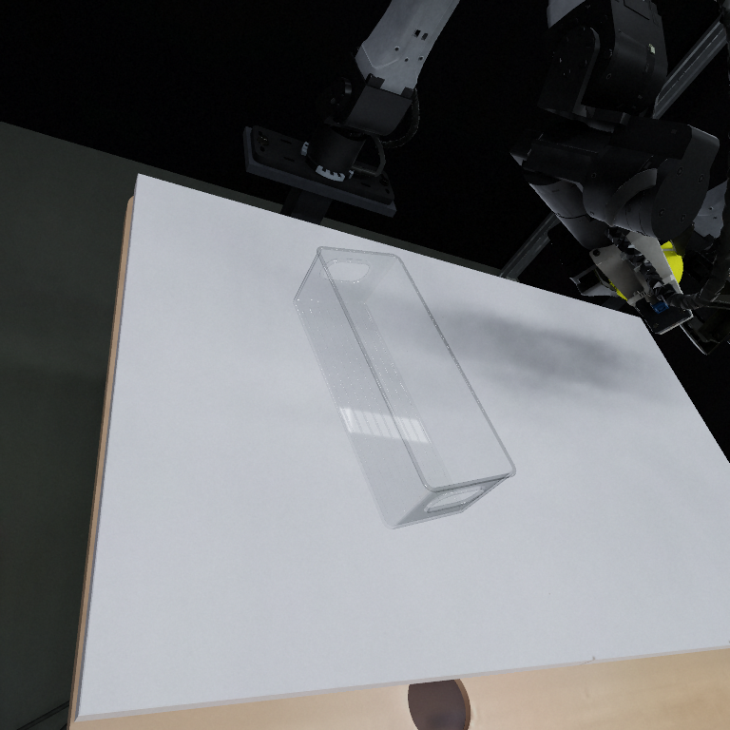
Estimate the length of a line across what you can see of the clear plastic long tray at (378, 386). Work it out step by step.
Actual size ≈ 26.3 cm
Opposite edges: (311, 264), (449, 515)
Size in the image = √((449 − 311)² + (515 − 264)²) = 286 px
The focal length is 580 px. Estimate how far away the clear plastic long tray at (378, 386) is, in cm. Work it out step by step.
Depth = focal length × actual size ÷ size in the image = 580 × 26.3 ÷ 286 = 53.3 cm
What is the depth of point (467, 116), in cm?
177.8
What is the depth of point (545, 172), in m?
0.442
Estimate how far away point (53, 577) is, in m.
0.955
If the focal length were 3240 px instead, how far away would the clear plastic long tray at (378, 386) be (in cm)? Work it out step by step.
Depth = focal length × actual size ÷ size in the image = 3240 × 26.3 ÷ 286 = 297.9 cm
